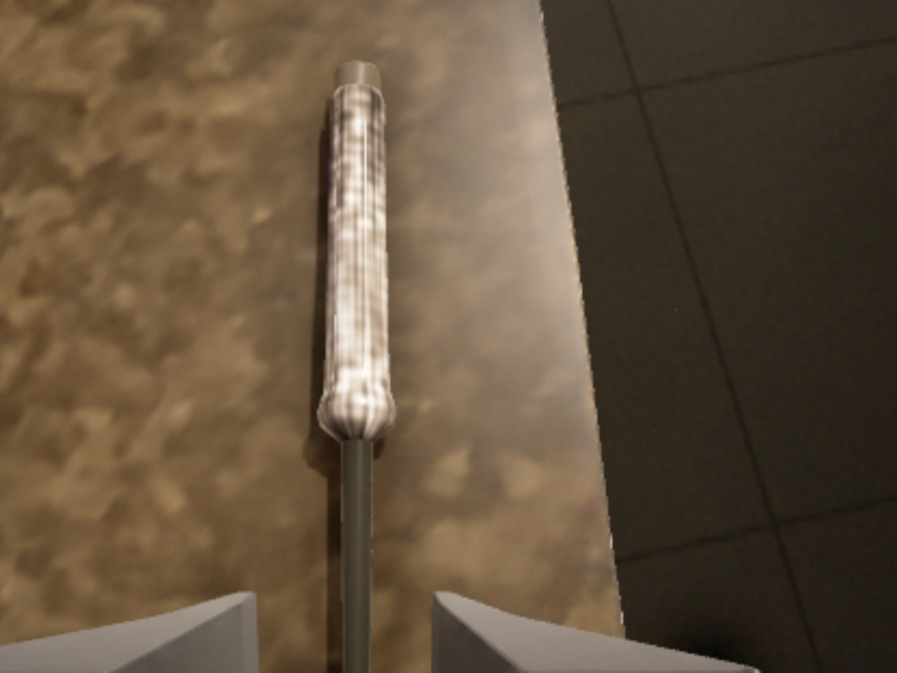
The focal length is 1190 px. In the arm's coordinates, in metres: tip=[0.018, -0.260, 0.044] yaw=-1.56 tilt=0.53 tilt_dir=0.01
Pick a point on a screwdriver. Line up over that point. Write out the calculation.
Screwdriver: pixel (361, 367)
Where the gripper would land: (349, 643)
Error right in the image ≈ 0.002 m
Error up in the image ≈ 0.046 m
Image right, in the arm's axes = (cos(yaw), sin(yaw)) = (cos(-1.56), sin(-1.56)) = (0.011, -1.000)
Image up, in the arm's axes = (-sin(yaw), cos(yaw)) = (1.000, 0.011)
Move = error right × image right + error up × image up = 0.002 × (0.011, -1.000) + 0.046 × (1.000, 0.011) = (0.046, -0.001) m
New position = tip + move = (0.018, -0.260) + (0.046, -0.001) = (0.064, -0.261) m
Distance to move = √(0.046² + (-0.001)²) = 0.046 m
Lined up before moving (within 0.02 m)? 0.046 ≥ 0.02, so no
